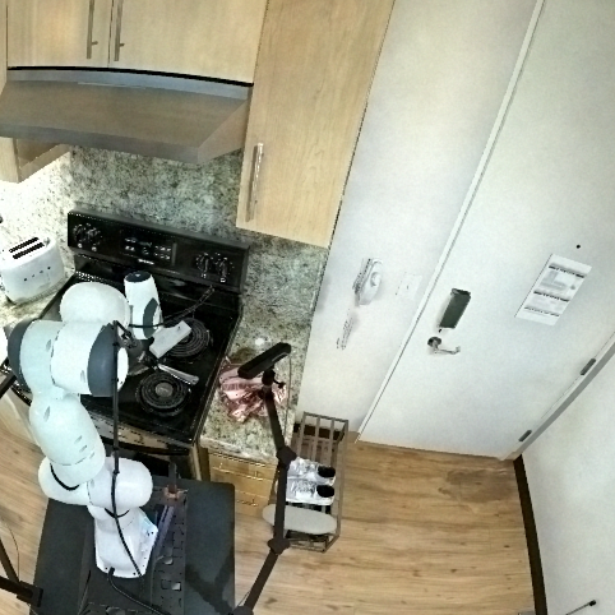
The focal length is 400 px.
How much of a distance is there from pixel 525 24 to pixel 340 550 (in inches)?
88.50

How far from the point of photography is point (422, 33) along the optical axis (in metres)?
0.901

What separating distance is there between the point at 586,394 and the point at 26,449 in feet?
9.839

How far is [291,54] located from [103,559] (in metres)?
1.282

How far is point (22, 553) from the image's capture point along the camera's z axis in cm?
136.1

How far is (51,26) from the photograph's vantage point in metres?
0.706

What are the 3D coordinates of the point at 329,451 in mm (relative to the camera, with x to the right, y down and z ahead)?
(97, 676, 1818)

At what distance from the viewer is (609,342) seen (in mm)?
1513

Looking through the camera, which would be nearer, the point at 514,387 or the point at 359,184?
the point at 359,184

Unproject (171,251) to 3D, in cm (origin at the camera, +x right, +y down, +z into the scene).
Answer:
(-49.2, -19.4, 139.2)

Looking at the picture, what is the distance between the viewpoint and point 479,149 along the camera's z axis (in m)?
1.096

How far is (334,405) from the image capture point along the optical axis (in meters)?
2.014

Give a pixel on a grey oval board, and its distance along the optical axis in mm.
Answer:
(308,525), 1497 mm

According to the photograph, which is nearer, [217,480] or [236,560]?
[217,480]

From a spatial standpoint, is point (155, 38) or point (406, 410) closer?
point (155, 38)

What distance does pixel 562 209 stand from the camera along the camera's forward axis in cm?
116.4

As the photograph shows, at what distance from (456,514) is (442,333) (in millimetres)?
1143

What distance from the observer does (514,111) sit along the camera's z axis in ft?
3.253

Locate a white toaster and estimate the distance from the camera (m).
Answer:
(28, 262), 1.356 m
